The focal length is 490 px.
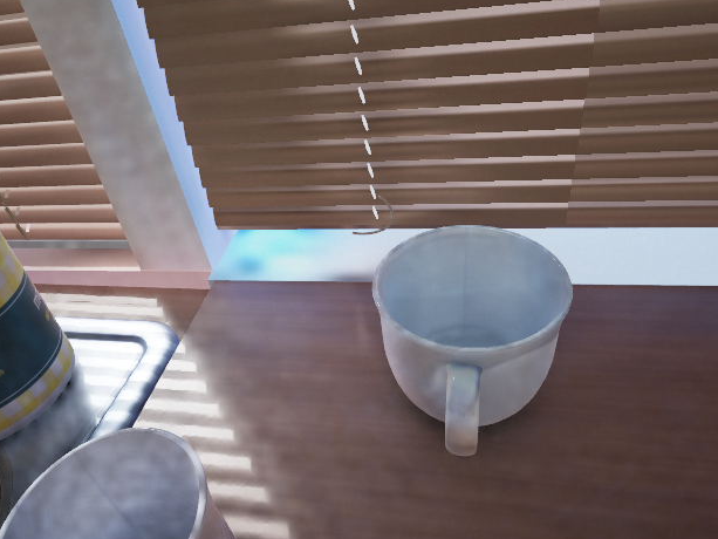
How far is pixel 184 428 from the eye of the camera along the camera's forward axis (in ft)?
1.027

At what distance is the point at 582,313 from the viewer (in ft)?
1.171

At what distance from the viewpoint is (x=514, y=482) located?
26.7 cm

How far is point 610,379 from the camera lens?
0.312m

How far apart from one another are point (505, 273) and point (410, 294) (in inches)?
2.39

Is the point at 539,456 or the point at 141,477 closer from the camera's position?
the point at 141,477

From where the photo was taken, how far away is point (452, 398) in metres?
0.229

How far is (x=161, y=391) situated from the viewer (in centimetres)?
33.9

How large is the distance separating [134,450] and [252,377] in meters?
0.129

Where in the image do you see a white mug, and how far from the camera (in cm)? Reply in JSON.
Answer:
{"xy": [429, 297], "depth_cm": 33.6}

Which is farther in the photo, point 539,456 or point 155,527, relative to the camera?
point 539,456

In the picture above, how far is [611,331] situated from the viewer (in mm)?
342

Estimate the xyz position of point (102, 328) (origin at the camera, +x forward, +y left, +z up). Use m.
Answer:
(0.393, 0.211, -0.049)

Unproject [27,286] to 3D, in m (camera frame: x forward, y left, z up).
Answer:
(0.319, 0.223, -0.012)

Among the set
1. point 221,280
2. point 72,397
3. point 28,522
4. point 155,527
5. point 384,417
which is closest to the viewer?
point 28,522

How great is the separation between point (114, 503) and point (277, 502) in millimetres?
85

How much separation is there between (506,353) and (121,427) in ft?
0.808

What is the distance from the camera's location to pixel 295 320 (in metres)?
0.381
